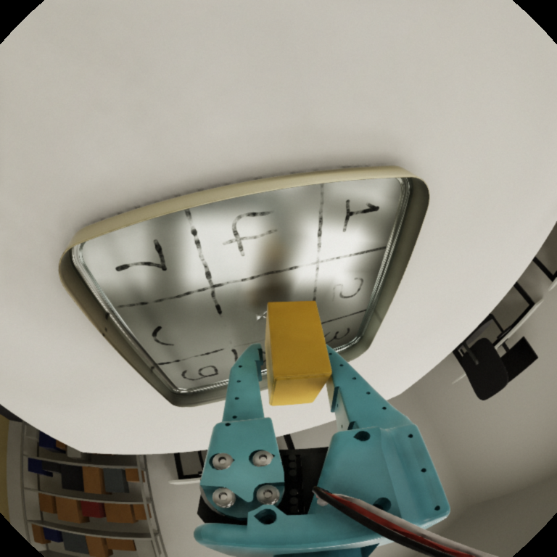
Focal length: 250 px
(1) What's the camera-distance offset of the point at column 443, row 242 beyond the point at column 288, row 56?
Solution: My estimate is 10.1 centimeters.
(2) The yellow block at column 291, row 371 is how far from the camera?
Solution: About 9.4 centimeters.
(3) Find the distance between the point at column 177, row 249 and the camera.
Solution: It's roughly 10.1 centimeters from the lens.
